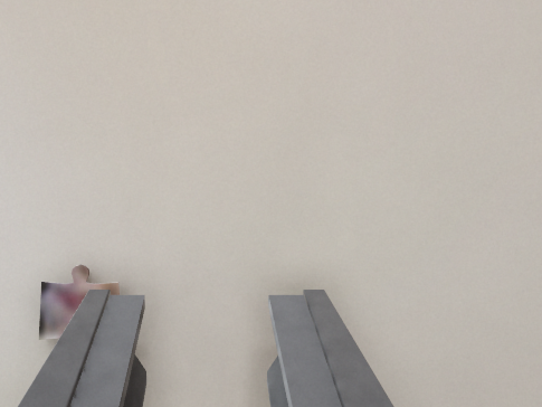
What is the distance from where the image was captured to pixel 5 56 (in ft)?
0.467

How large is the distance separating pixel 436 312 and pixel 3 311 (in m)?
0.114

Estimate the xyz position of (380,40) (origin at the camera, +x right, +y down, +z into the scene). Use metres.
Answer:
(0.030, -0.046, 0.154)

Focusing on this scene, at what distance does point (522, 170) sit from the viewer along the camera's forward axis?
160 millimetres

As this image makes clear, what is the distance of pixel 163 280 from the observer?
14.9 cm

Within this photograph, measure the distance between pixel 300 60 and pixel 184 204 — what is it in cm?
5.1

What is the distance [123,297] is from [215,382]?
0.146 ft

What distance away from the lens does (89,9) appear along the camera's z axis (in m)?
0.145

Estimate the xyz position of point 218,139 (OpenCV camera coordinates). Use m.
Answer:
(-0.015, -0.018, 0.150)

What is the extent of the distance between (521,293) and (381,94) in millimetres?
64

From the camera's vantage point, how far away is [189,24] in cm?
14.8

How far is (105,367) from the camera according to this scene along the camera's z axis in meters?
0.097

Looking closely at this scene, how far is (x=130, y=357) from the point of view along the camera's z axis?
0.328 feet

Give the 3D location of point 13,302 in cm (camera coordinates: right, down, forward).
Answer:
(-6.8, 2.6, 14.5)

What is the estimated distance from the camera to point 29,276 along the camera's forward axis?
145mm

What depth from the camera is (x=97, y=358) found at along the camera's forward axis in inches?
3.90

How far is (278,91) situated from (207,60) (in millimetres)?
22
